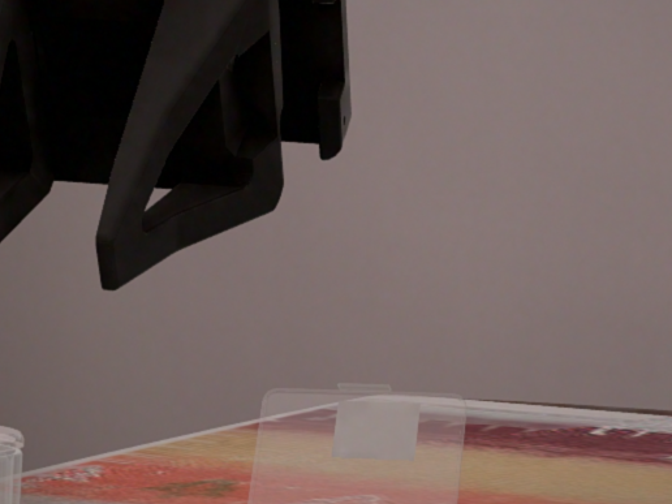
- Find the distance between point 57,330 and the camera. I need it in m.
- 2.21 m
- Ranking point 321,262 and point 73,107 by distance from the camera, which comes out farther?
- point 321,262
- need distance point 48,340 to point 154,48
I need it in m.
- 1.74 m
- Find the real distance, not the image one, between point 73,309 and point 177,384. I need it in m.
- 0.14 m
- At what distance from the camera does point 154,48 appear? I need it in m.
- 0.49 m
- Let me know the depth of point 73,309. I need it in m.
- 2.20 m
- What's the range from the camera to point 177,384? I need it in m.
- 2.14 m
